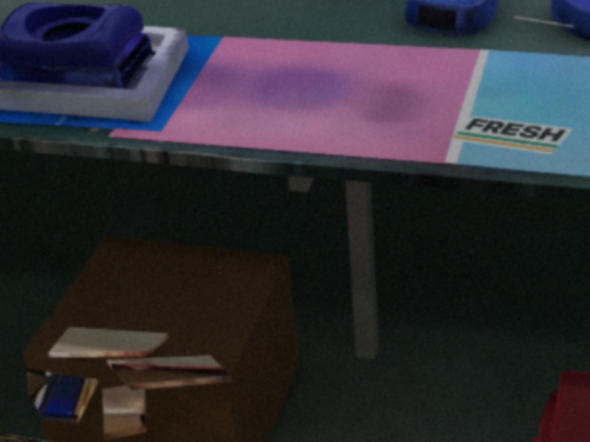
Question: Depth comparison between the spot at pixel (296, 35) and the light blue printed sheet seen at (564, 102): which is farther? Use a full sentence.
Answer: Comparing the light blue printed sheet seen at (564, 102) and the spot at pixel (296, 35), the more distant object is the spot at pixel (296, 35).

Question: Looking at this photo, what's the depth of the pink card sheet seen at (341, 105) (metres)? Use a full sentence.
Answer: The image puts the pink card sheet seen at (341, 105) at a depth of 1.86 m.

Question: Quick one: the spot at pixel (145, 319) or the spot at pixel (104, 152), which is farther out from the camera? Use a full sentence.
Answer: Ranking the spot at pixel (104, 152) and the spot at pixel (145, 319) by depth, the farther comes out as the spot at pixel (145, 319).

